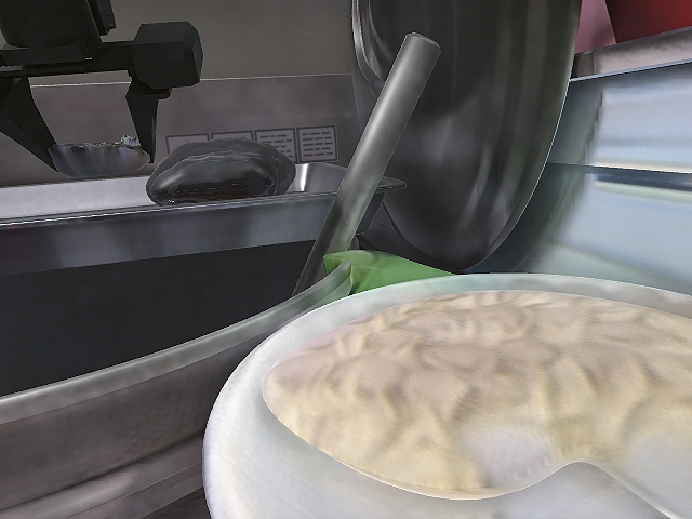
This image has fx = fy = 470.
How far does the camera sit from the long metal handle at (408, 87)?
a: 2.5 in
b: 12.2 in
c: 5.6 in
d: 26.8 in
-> b
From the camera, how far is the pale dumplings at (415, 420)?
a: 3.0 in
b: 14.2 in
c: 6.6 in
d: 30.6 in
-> c
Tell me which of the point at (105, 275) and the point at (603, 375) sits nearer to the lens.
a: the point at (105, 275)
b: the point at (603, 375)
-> b
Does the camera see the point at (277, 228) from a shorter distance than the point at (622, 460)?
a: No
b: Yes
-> a
